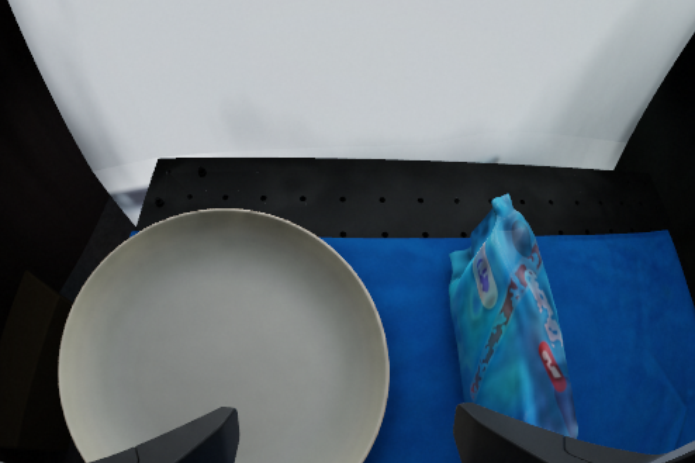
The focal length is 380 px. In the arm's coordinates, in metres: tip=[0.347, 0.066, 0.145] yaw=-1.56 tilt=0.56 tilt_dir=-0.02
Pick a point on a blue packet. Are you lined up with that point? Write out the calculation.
Blue packet: pixel (509, 314)
Going straight down, the gripper lands at: (334, 425)
Gap right in the image ≈ 0.084 m
Gap up in the image ≈ 0.046 m
Image right, in the arm's axes = (cos(yaw), sin(yaw)) = (cos(-1.56), sin(-1.56)) = (0.011, -1.000)
Image up, in the arm's axes = (-sin(yaw), cos(yaw)) = (1.000, 0.011)
Move = gap right × image right + gap up × image up = 0.084 × (0.011, -1.000) + 0.046 × (1.000, 0.011) = (0.047, -0.083) m
Goal = tip + move = (0.347, 0.066) + (0.047, -0.083) = (0.394, -0.017) m
Length of the move = √(0.047² + (-0.083)²) = 0.095 m
Lined up (within 0.02 m)? 0.095 ≥ 0.02, so no
